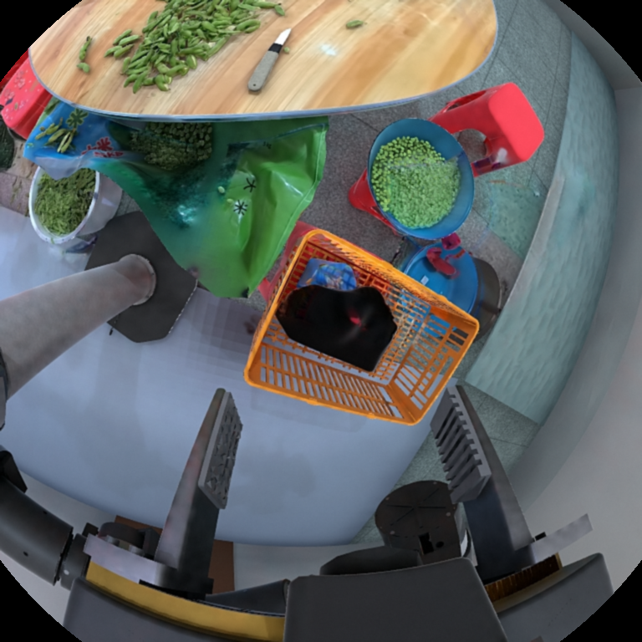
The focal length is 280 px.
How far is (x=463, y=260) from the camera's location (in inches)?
46.19

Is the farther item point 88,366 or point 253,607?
point 88,366

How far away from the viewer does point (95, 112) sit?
0.809 ft

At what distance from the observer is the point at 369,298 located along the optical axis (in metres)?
0.669

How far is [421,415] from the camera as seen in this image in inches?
26.88

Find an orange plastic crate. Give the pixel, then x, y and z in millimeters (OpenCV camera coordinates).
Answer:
(402, 400), at (242, 237, 773)

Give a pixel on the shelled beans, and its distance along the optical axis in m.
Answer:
[427, 191], 0.833 m

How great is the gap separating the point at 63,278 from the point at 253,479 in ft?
4.836

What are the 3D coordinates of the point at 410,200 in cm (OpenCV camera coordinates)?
(29.9, -40.5, 83.2)

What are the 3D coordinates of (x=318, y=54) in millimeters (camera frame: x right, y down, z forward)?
(-3, -426, 295)

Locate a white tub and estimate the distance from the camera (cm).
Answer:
(94, 221), 75.2 cm

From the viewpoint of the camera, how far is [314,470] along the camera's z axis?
152.4 centimetres

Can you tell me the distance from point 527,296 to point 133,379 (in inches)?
92.62

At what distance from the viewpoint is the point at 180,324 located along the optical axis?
1101 millimetres

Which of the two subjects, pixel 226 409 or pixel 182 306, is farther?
pixel 182 306

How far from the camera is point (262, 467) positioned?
144.0 cm

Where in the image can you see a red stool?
(491, 113)

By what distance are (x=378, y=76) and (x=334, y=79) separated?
0.257ft

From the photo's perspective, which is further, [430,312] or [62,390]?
[62,390]

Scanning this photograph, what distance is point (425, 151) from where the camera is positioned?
30.62 inches

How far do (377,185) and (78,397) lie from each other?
1.773 metres

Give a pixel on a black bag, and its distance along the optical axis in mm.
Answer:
(336, 323), 607 mm
